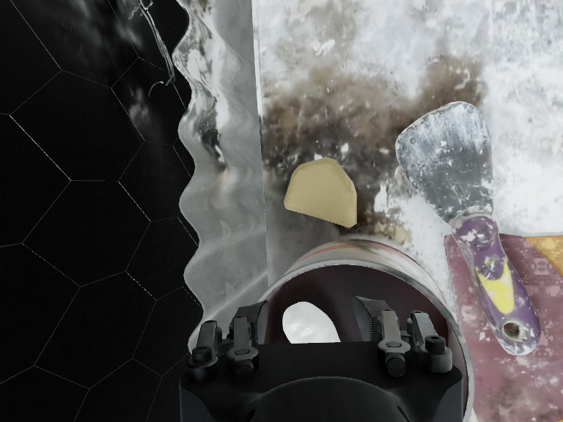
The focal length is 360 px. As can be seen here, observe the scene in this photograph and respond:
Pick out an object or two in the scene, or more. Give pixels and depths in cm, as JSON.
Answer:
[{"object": "purple handled putty knife", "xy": [457, 132], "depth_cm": 28.2}, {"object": "tan sponge", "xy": [318, 181], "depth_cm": 29.2}]

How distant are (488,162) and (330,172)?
0.411 feet

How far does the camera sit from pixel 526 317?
0.270 m

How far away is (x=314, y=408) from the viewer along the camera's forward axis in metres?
0.079

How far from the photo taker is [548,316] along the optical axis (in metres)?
0.285

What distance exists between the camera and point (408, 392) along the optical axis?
10.5 centimetres

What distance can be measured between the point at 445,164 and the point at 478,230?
5.9 cm

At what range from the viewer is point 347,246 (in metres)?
0.299

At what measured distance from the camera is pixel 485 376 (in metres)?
0.302

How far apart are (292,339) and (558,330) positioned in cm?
22.1

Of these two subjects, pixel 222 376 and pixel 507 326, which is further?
pixel 507 326

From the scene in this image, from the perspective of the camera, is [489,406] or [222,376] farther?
[489,406]

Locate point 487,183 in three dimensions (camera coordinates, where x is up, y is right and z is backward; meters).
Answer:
(0.022, 0.165, -0.279)

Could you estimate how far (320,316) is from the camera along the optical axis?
1.049 feet

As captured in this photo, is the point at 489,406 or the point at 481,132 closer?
the point at 481,132

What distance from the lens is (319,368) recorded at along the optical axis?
4.80 inches

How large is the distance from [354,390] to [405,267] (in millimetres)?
198

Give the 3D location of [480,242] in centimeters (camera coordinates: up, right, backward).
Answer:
(-2.5, 15.8, -27.7)
